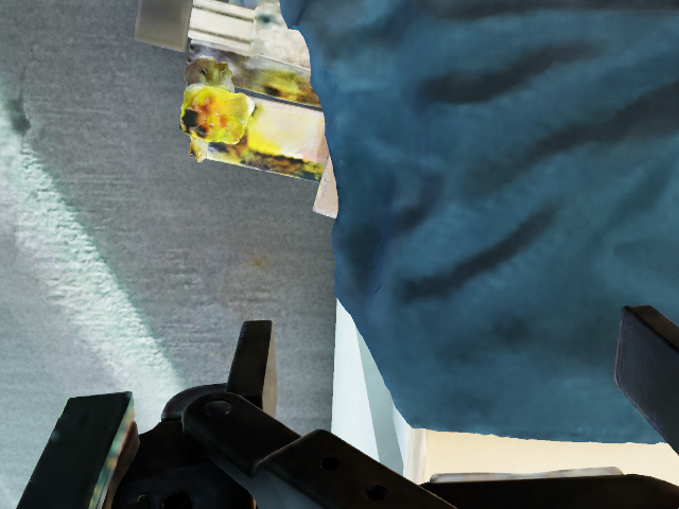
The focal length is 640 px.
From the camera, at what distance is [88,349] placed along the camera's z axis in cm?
101.4

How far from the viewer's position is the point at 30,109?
0.907 meters

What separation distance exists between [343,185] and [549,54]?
0.080m

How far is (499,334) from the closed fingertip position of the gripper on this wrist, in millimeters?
66

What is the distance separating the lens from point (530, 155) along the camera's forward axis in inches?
8.33

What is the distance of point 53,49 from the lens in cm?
88.6

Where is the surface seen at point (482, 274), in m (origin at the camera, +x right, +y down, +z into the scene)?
(0.050, 0.007, 0.223)

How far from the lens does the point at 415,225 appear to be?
8.56 inches

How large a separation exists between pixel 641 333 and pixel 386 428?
332mm

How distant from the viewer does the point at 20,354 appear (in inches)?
39.82

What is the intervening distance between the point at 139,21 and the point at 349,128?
74.0 centimetres

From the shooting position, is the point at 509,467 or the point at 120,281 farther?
the point at 120,281

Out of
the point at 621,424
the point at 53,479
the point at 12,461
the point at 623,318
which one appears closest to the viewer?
the point at 53,479

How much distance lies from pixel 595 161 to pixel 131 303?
0.892 meters

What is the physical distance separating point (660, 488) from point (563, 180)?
0.138 metres

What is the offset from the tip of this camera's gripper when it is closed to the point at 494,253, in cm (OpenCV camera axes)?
(2.7, -2.0, 4.9)

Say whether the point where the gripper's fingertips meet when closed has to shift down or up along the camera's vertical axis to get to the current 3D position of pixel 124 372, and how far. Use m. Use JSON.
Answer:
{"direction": "down", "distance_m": 0.171}

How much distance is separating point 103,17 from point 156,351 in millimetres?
503

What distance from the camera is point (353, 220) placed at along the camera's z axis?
234 millimetres

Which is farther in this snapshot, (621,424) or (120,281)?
(120,281)

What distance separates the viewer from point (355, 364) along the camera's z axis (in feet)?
2.092

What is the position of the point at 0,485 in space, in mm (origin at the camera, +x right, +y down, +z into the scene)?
(-571, 389, 1076)

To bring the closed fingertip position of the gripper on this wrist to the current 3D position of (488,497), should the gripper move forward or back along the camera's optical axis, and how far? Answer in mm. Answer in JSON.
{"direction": "back", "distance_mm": 81}

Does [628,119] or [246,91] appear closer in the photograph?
[628,119]

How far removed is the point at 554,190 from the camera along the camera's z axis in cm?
21.5

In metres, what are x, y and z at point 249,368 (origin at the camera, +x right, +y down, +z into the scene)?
(-0.018, 0.023, 0.130)

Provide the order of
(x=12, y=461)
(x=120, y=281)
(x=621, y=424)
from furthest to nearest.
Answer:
1. (x=12, y=461)
2. (x=120, y=281)
3. (x=621, y=424)
